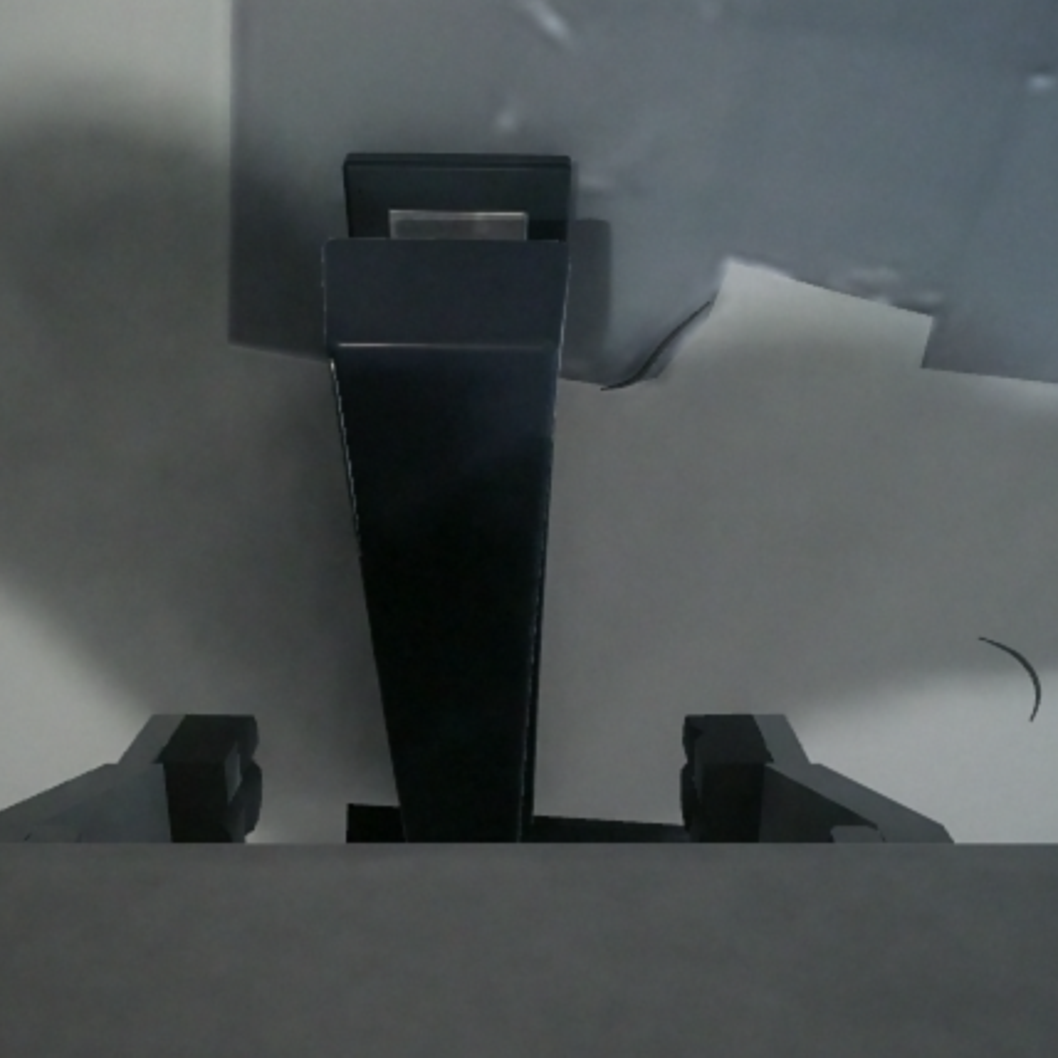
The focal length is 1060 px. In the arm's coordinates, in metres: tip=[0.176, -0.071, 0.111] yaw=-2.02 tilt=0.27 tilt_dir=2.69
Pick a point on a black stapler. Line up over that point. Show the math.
Black stapler: at (431, 525)
Going straight down, the gripper lands at: (477, 641)
Gap right in the image ≈ -0.006 m
Gap up in the image ≈ 0.027 m
Image right, in the arm's axes = (cos(yaw), sin(yaw)) = (cos(-2.02), sin(-2.02)) = (-0.434, -0.901)
Image up, in the arm's axes = (-sin(yaw), cos(yaw)) = (0.901, -0.434)
Move = gap right · image right + gap up · image up = -0.006 · (-0.434, -0.901) + 0.027 · (0.901, -0.434) = (0.027, -0.006) m
New position = tip + move = (0.176, -0.071) + (0.027, -0.006) = (0.203, -0.077) m
Distance to move = √(0.027² + (-0.006)²) = 0.028 m
Lined up to begin with (within 0.02 m)? 0.028 ≥ 0.02, so no
